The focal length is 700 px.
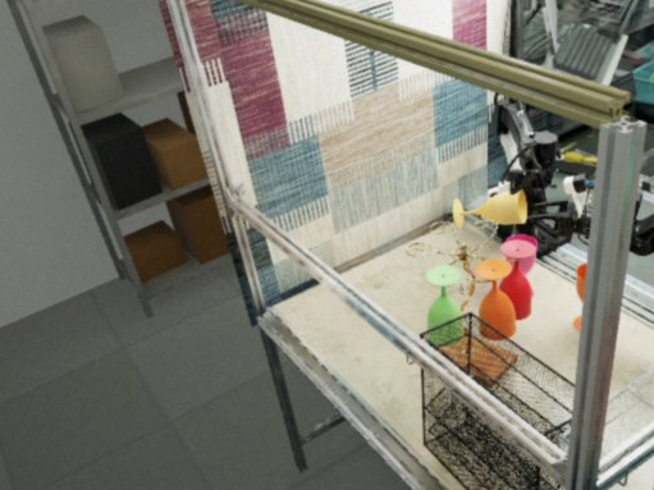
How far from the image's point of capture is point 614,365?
163.9 centimetres

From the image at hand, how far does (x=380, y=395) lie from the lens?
5.483 ft

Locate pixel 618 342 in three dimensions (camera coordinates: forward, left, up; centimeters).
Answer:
(170.4, -72.3, -24.2)

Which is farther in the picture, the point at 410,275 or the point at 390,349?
the point at 410,275

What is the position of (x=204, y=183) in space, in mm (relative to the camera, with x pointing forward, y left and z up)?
(3285, 565, 276)

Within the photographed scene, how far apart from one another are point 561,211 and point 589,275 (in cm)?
96.8

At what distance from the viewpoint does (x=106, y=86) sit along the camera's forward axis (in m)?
2.971

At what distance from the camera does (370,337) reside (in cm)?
186.3

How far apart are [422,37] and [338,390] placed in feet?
3.498

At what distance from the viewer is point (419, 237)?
2320mm

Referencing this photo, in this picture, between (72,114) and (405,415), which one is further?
(72,114)

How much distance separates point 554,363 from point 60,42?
7.302 feet

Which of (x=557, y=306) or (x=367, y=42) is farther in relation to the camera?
(x=557, y=306)

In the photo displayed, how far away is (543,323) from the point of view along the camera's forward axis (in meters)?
1.804

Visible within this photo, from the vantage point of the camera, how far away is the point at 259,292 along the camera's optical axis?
2033mm

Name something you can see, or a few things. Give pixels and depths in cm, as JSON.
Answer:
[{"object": "yellow wine glass", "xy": [515, 214], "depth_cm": 168.7}, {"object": "orange wine glass", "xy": [494, 305], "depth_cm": 148.8}, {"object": "green wine glass", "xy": [451, 276], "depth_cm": 146.7}, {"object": "black mesh shelf organizer", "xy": [444, 424], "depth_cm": 131.2}]

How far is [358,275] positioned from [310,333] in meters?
0.285

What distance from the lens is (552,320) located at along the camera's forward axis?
1.808 meters
